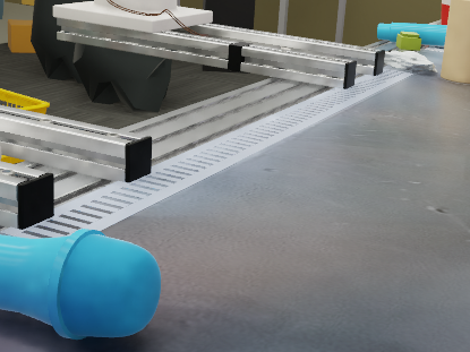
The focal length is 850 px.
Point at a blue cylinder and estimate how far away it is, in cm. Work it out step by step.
Pixel: (112, 291)
Edge pixels: (54, 237), (54, 330)
Size in the image = 330 − 237 = 93 px
True size ≈ 4.2 cm
Depth = focal length × true size / size in the image = 850 × 4.2 / 93 = 38.4 cm
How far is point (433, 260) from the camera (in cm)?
52.1
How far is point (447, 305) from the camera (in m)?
0.46
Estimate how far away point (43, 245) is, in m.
0.39
